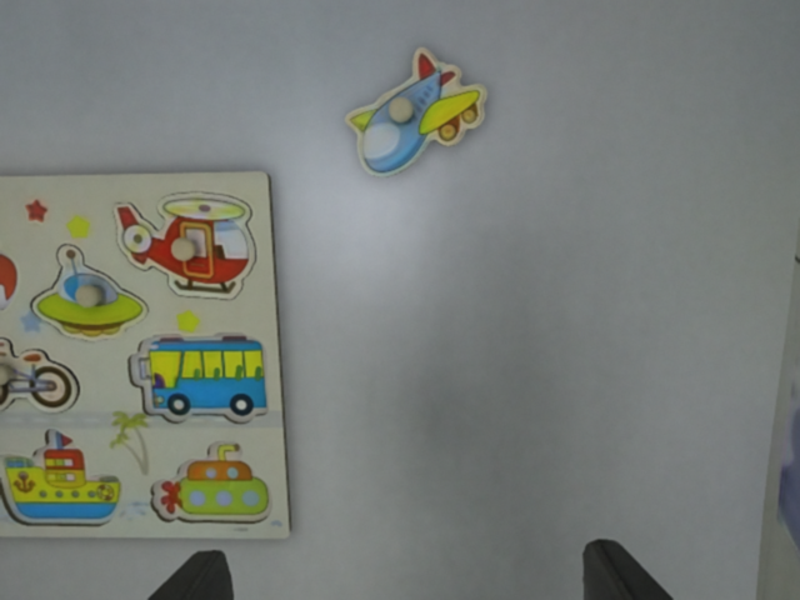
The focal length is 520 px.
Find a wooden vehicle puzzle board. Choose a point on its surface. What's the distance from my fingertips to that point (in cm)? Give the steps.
Where the fingertips would meet: at (405, 566), depth ≈ 9.3 cm
Wooden vehicle puzzle board: at (149, 450), depth ≈ 32.0 cm
Ahead = object depth − fingertip depth = 32.0 − 9.3 = 22.7 cm
Right of the fingertips ≈ -15.5 cm
Down from the fingertips ≈ 4.5 cm
Straight-line distance = √(ahead² + right² + down²) = √(22.7² + (-15.5)² + 4.5²) = 27.9 cm
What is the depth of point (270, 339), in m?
0.307
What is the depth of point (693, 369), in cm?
30.5
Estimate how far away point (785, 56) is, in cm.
27.8
